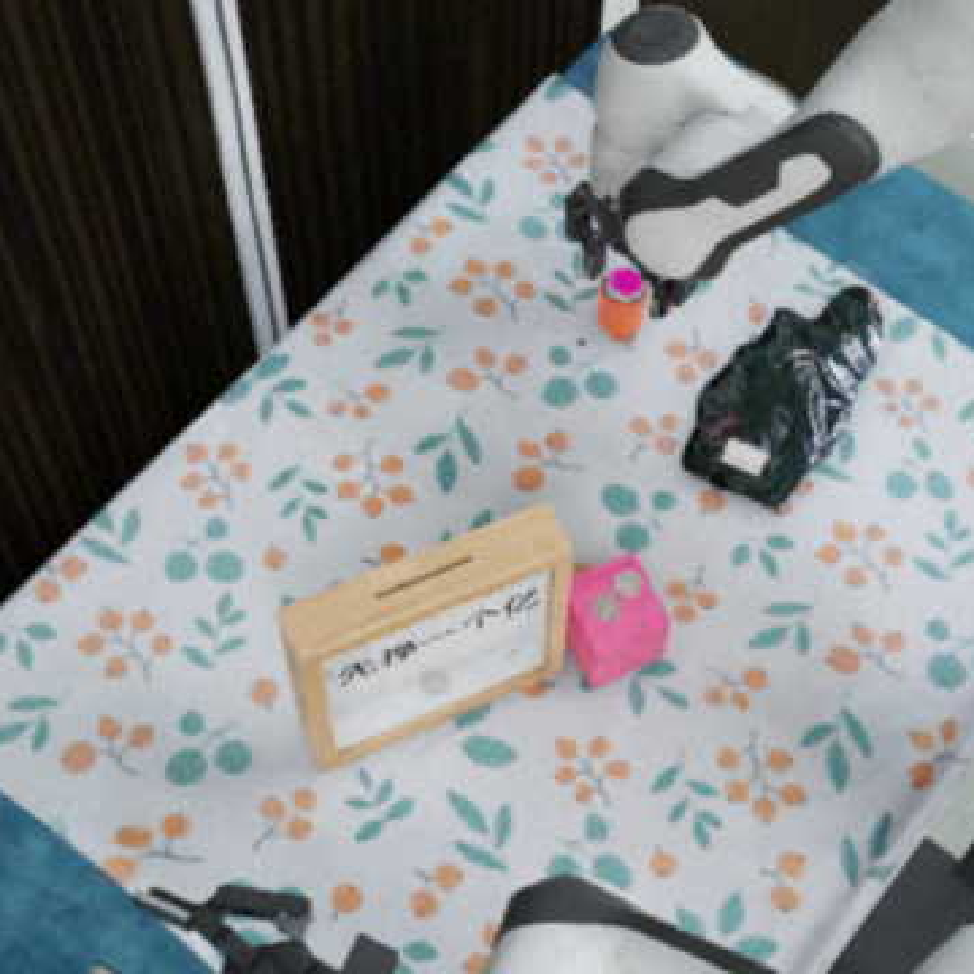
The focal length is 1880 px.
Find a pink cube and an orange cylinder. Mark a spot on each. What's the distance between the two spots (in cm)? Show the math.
Pink cube: pixel (645, 642), depth ≈ 155.9 cm
Orange cylinder: pixel (626, 309), depth ≈ 173.5 cm
Gap across the image ≈ 29.3 cm
Depth gap = 173.5 - 155.9 = 17.6 cm
Total distance = sqrt(gap across the image^2 + depth gap^2) = sqrt(29.3^2 + 17.6^2) = 34.2 cm
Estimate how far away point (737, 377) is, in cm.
173.4
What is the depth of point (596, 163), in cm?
156.0
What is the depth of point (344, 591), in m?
1.39
